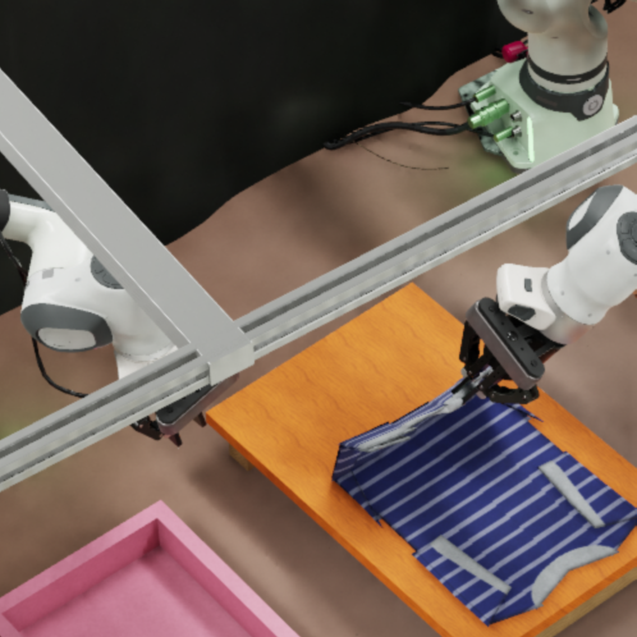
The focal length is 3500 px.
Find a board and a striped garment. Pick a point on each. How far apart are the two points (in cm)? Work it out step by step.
Board: at (274, 418), depth ≈ 460.7 cm
Striped garment: at (496, 477), depth ≈ 450.9 cm
Offset in the image plane ≈ 29.3 cm
Depth offset = 460.7 - 450.9 = 9.8 cm
Straight-line distance = sqrt(offset in the image plane^2 + depth offset^2) = sqrt(29.3^2 + 9.8^2) = 30.9 cm
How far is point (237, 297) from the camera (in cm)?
487.0
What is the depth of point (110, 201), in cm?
330.2
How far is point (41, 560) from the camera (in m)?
4.58
